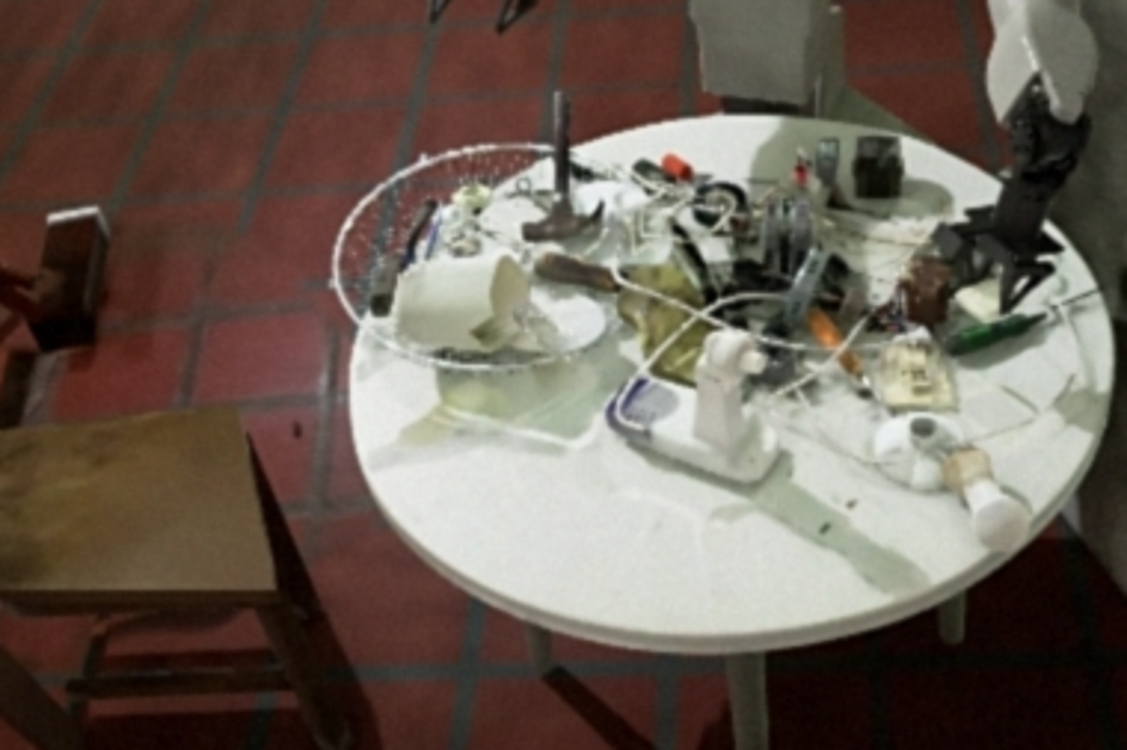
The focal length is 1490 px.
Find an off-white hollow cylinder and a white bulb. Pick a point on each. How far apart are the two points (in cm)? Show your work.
Off-white hollow cylinder: at (481, 297), depth ≈ 178.2 cm
White bulb: at (971, 469), depth ≈ 162.7 cm
Difference in the image plane ≈ 58.7 cm
Depth difference = 178.2 - 162.7 = 15.5 cm
Straight-line distance = √(difference in the image plane² + depth difference²) = √(58.7² + 15.5²) = 60.7 cm
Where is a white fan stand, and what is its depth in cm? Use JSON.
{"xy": [695, 434], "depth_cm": 170.8}
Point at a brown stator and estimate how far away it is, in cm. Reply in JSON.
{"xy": [917, 280], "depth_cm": 181.3}
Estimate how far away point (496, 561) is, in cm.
167.5
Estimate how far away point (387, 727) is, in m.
2.370
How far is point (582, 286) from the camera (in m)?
1.903
